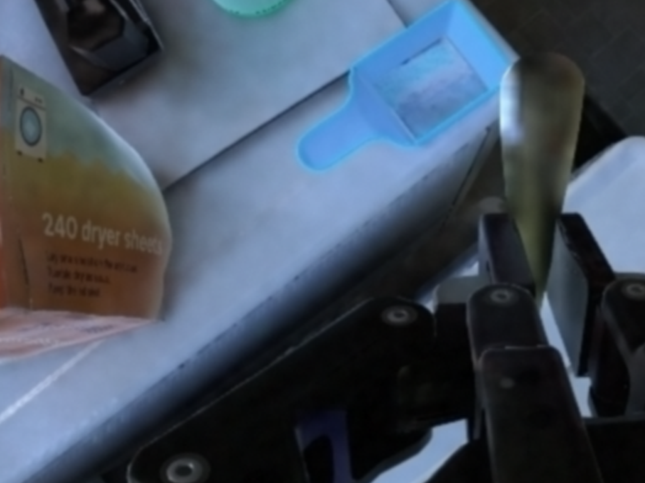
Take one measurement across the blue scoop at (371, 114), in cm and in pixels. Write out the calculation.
Actual size ≈ 12.8 cm
Opposite edges: (301, 162), (488, 38)
Size in the image = √((488 - 301)² + (162 - 38)²) = 224 px
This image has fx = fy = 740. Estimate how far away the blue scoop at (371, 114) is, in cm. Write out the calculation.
Distance from the camera = focal length · actual size / size in the image = 740 · 12.8 / 224 = 42.3 cm
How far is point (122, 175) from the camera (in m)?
0.368
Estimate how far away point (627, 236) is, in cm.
43.3
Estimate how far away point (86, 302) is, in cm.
32.3
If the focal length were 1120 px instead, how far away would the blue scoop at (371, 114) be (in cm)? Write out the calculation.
Distance from the camera = focal length · actual size / size in the image = 1120 · 12.8 / 224 = 64.0 cm
